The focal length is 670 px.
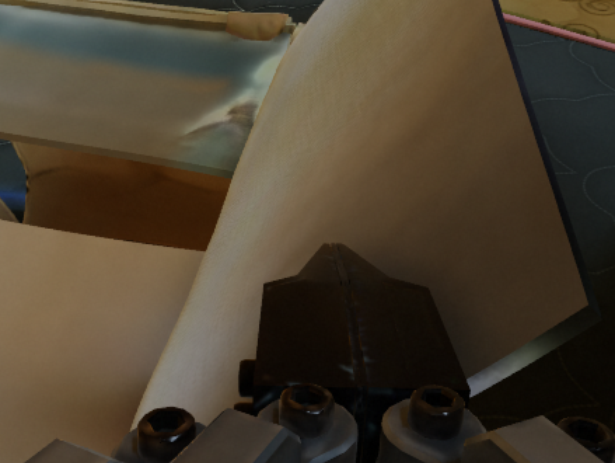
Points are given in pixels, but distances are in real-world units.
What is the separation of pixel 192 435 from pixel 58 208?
502mm

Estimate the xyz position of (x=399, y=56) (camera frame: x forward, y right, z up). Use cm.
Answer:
(18.2, 2.4, 4.6)

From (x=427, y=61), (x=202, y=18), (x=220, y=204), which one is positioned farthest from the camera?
(x=220, y=204)

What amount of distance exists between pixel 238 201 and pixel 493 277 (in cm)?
13.1

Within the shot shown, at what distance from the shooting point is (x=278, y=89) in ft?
0.91

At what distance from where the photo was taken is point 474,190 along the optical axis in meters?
0.12

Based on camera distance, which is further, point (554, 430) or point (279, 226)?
point (279, 226)

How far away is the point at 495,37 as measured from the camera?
0.14 meters

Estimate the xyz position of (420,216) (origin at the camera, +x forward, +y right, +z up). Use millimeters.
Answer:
(127, 21, 3)

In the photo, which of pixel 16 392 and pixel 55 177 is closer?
pixel 16 392

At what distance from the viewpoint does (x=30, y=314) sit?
235 millimetres

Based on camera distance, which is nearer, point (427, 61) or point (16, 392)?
point (427, 61)

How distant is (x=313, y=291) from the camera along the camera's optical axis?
9.4cm

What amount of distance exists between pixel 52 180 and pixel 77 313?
12.40 inches

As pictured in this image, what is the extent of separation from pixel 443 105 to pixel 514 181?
0.04 m

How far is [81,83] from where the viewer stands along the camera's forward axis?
36.7 cm

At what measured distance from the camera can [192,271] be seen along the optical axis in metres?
0.24

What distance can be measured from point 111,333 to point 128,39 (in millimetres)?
222

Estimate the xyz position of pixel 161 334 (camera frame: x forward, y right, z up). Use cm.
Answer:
(22.9, -5.1, -3.6)

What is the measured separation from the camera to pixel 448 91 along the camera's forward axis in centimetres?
14.7

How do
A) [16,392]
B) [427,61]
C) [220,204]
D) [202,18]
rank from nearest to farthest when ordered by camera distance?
[427,61] < [16,392] < [202,18] < [220,204]

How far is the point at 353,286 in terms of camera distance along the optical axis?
0.313 feet

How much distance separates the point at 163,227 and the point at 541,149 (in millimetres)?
429
